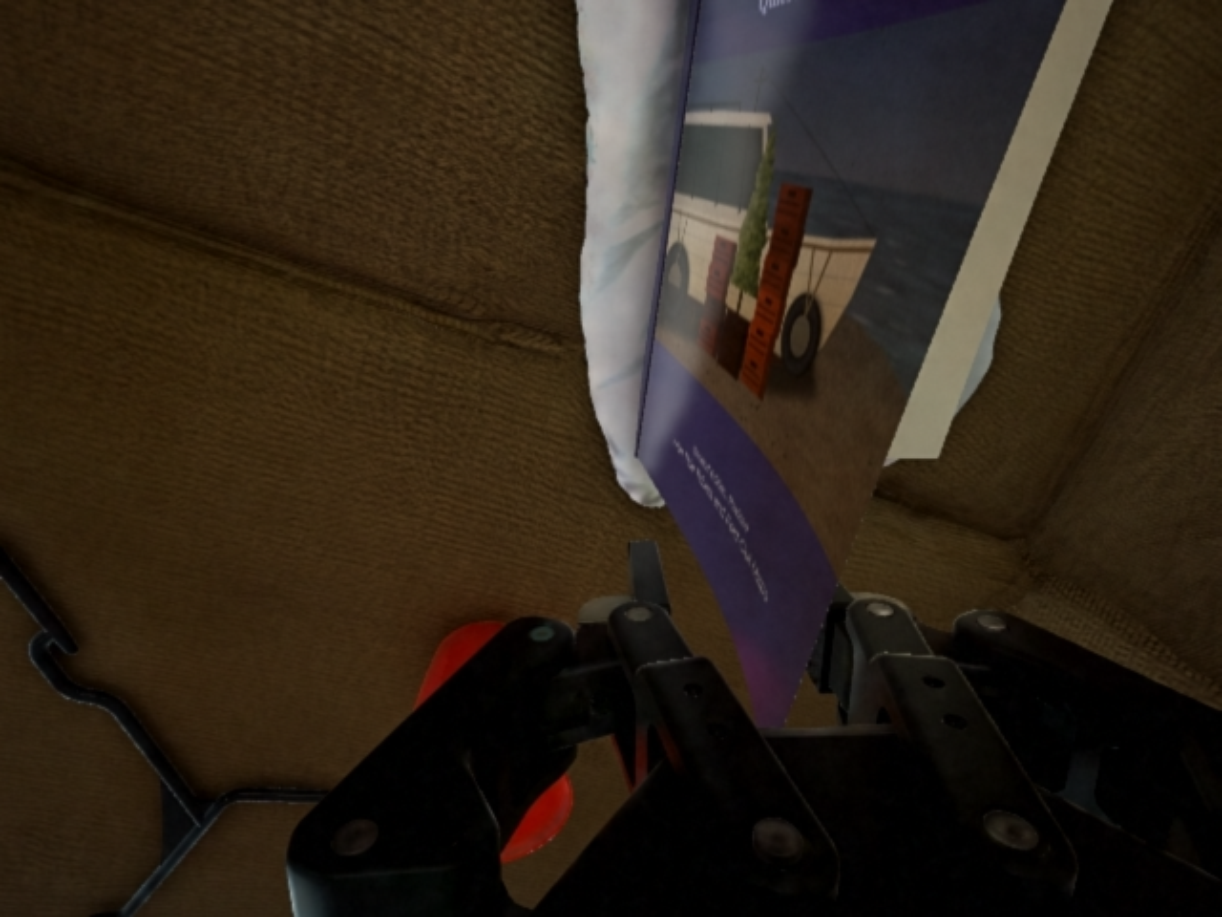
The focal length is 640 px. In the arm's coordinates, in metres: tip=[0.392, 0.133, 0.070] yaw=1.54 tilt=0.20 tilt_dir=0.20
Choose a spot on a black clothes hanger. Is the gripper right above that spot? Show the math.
Black clothes hanger: pixel (186, 824)
Spot straight below the gripper: (671, 458)
Error right in the picture ≈ -0.253 m
Error up in the picture ≈ -0.234 m
Picture right, in the arm's axes = (cos(yaw), sin(yaw)) = (cos(1.54), sin(1.54)) = (0.031, 1.000)
Picture up, in the arm's axes = (-sin(yaw), cos(yaw)) = (-1.000, 0.031)
Move = error right × picture right + error up × picture up = -0.253 × (0.031, 1.000) + (-0.234) × (-1.000, 0.031) = (0.226, -0.260) m
Goal = tip + move = (0.392, 0.133) + (0.226, -0.260) = (0.618, -0.127) m
Length of the move = √(0.226² + (-0.260)²) = 0.344 m
Lined up (within 0.02 m)? 0.344 ≥ 0.02, so no
